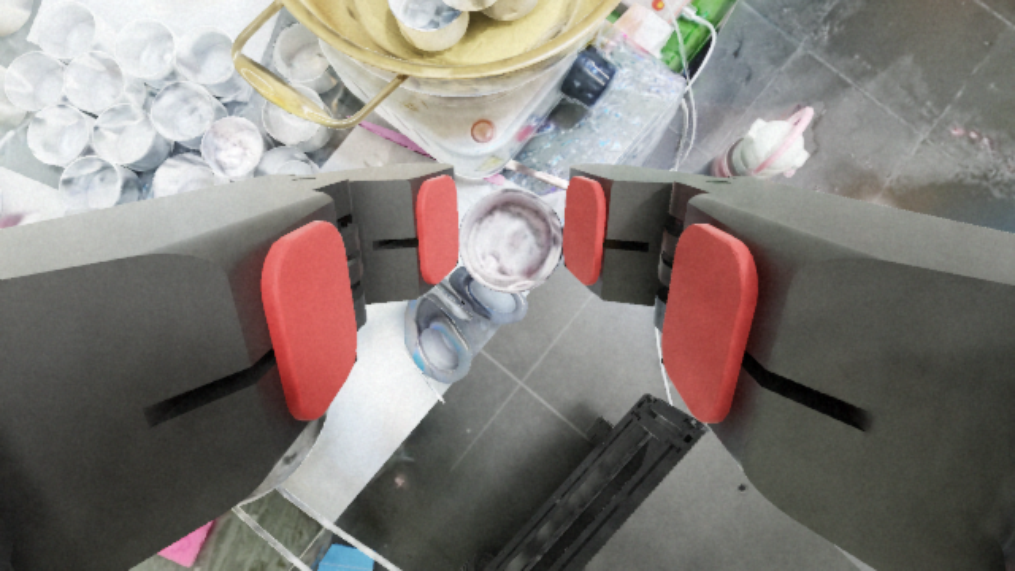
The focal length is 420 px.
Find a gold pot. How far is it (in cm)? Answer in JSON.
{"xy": [520, 43], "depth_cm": 23.5}
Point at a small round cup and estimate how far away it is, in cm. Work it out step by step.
Pixel: (503, 243)
Edge pixels: (510, 187), (510, 293)
Span in pixels = 293 − 187 = 106 px
Physical span ≈ 4.5 cm
Distance from the camera = focal length × physical span ÷ span in pixels = 420 × 4.5 ÷ 106 = 17.8 cm
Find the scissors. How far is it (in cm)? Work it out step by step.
Pixel: (425, 306)
Edge pixels: (436, 380), (439, 290)
Span in pixels = √((439 − 436)² + (380 − 290)²) = 90 px
Physical span ≈ 6.1 cm
Distance from the camera = focal length × physical span ÷ span in pixels = 420 × 6.1 ÷ 90 = 28.5 cm
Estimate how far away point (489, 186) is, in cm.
29.4
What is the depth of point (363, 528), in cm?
78.6
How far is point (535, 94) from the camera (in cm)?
24.9
